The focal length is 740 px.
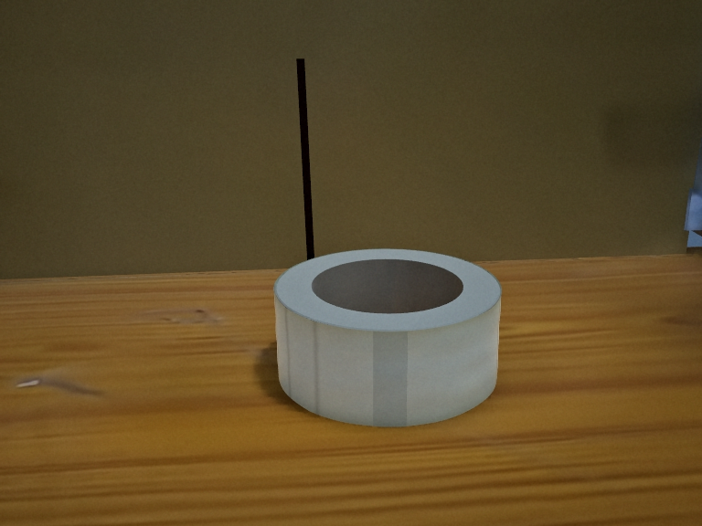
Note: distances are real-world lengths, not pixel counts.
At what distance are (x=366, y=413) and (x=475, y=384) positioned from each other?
54 mm

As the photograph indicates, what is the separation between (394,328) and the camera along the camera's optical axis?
323 mm

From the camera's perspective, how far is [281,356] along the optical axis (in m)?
0.364

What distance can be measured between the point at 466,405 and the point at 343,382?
6.1cm

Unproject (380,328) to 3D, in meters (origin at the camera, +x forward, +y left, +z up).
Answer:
(0.324, -0.013, -0.029)

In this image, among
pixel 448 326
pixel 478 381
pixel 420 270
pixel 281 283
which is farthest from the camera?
pixel 420 270

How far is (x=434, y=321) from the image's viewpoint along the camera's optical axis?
0.329 m

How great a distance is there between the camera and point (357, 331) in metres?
0.323

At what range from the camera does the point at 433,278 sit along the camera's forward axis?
0.403 meters

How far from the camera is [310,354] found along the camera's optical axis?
340 mm

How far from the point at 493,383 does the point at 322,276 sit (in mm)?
104

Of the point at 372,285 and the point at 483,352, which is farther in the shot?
the point at 372,285

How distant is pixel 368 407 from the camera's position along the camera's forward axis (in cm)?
33.5

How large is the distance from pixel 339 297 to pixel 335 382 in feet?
0.263

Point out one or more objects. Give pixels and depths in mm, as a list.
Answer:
- white tape roll (405, 358): 325 mm

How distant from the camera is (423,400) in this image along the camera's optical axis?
33.5 centimetres

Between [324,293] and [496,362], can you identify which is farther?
[324,293]

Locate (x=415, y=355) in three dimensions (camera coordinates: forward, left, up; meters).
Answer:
(0.326, -0.028, -0.041)
